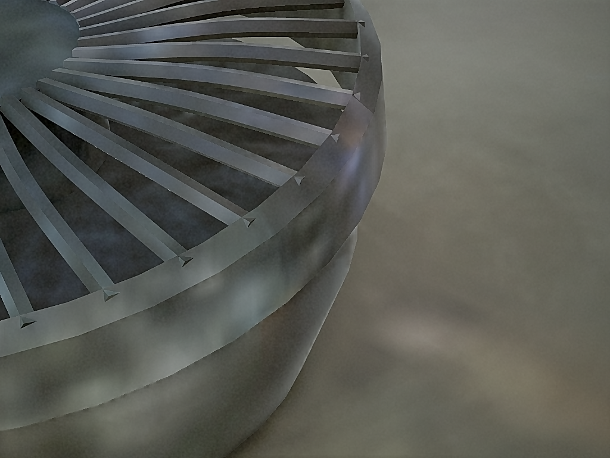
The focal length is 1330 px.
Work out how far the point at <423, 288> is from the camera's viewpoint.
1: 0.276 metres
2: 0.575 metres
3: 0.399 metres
3
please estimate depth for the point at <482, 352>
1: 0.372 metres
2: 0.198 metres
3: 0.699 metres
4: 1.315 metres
1
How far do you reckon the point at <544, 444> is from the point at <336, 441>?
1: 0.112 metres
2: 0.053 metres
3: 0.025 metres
2
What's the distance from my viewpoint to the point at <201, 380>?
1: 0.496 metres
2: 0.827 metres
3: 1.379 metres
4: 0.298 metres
4
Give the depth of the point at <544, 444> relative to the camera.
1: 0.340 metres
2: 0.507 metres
1
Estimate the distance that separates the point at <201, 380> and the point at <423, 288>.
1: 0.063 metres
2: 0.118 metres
2
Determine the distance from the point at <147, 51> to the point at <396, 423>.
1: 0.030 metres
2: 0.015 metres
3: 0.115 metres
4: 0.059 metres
3
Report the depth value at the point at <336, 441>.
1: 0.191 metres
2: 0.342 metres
2
